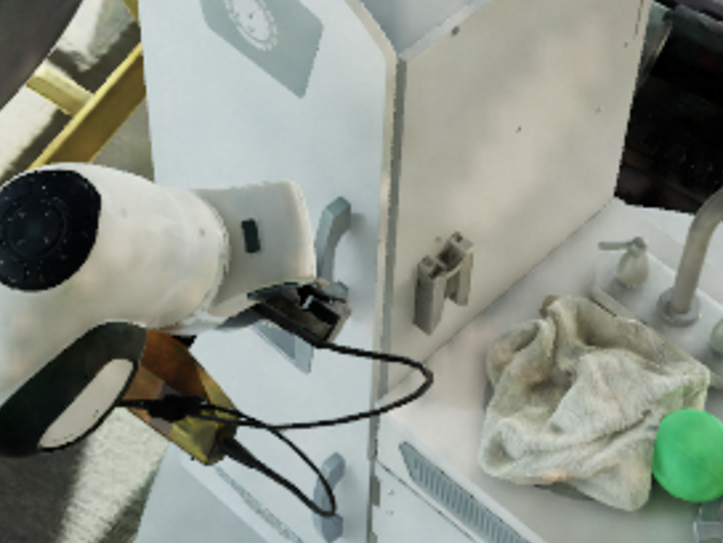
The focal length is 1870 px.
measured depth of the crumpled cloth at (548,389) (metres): 1.50
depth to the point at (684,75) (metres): 3.12
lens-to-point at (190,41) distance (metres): 1.36
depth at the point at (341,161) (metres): 1.30
